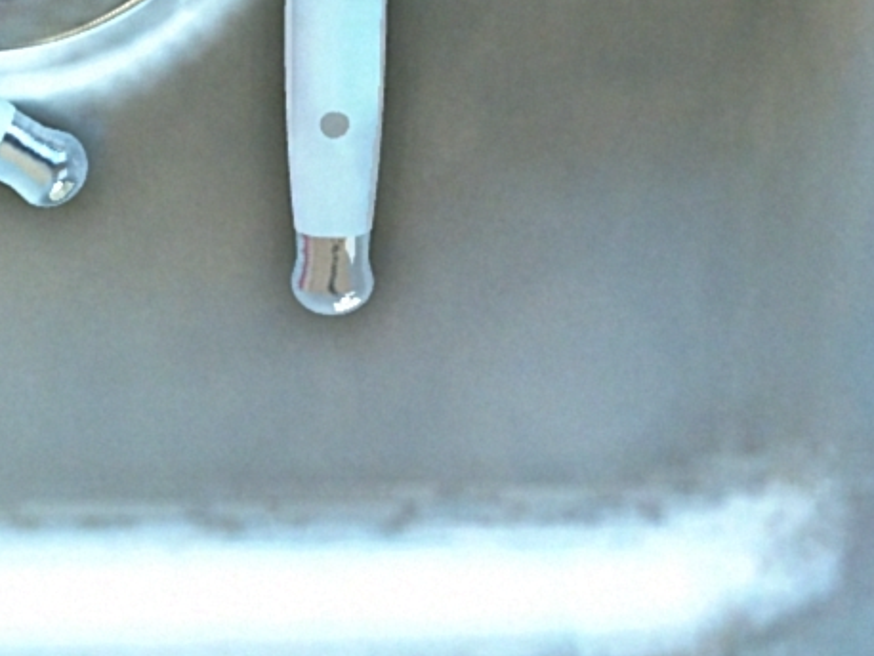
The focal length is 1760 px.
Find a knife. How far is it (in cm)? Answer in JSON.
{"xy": [332, 246], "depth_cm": 31.3}
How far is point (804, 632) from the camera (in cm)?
32.4
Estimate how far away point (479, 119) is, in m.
0.312
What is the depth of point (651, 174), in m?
0.315
